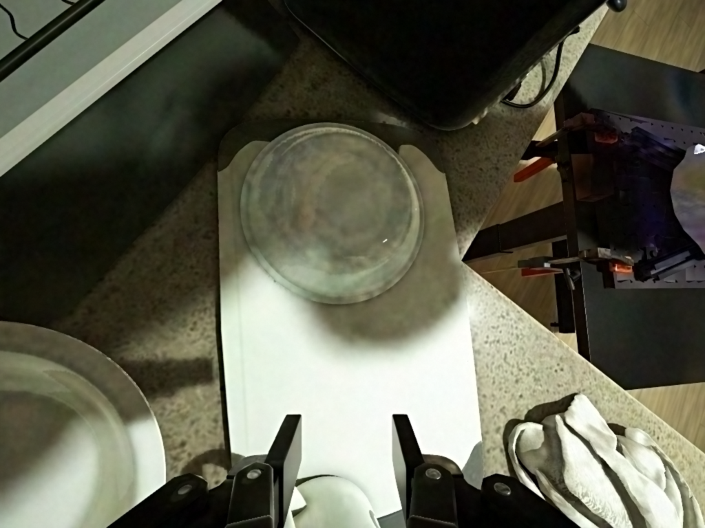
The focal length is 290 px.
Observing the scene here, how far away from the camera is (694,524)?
291 mm

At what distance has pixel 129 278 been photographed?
0.244 metres

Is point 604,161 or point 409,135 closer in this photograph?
point 409,135

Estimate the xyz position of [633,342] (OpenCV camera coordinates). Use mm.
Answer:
(443, 123, 459)

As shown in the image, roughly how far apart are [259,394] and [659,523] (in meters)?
0.385

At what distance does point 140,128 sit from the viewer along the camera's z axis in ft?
0.846

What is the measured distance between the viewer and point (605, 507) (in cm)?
27.1

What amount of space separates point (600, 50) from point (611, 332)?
0.498m

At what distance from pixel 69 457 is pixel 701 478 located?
68.4 centimetres

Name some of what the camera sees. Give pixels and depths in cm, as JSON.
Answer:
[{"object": "black cord", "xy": [558, 56], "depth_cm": 37.4}, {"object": "translucent round dish", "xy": [325, 208], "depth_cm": 23.7}]

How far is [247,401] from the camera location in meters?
0.246

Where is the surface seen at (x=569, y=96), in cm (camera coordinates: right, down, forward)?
(36.5, -28.3, 49.0)

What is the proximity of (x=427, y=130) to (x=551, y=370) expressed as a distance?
0.311 meters

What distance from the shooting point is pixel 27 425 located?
8.34 inches

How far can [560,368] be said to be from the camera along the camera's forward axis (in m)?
0.338

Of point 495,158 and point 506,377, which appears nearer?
point 506,377

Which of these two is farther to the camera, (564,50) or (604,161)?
(604,161)

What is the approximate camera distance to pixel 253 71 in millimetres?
288
